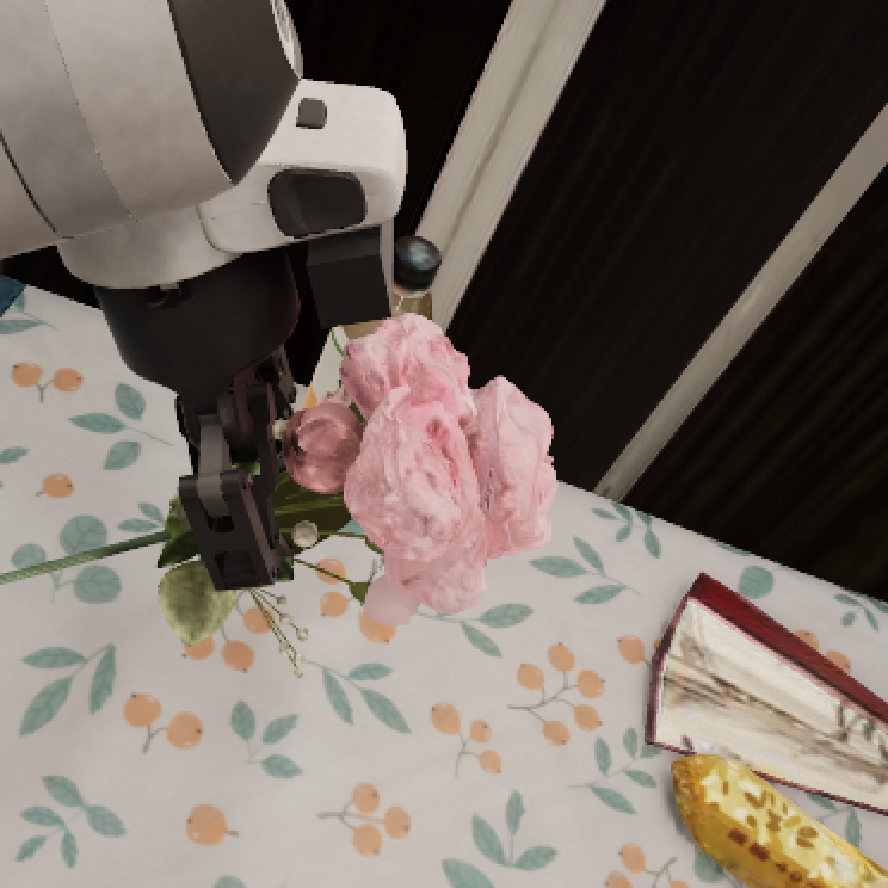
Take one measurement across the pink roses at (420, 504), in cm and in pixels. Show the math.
Actual span ~ 10.0 cm
Endpoints: (312, 405), (486, 564)
Apparent span = sqrt((486 - 312)**2 + (564 - 405)**2) = 236 px
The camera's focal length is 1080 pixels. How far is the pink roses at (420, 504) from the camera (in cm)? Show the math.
Depth = focal length * actual span / apparent span = 1080 * 10.0 / 236 = 45.8 cm
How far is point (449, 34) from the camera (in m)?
0.858
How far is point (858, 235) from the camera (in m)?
1.259
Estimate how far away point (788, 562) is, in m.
1.455
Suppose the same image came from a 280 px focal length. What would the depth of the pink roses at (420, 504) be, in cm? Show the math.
Depth = focal length * actual span / apparent span = 280 * 10.0 / 236 = 11.9 cm
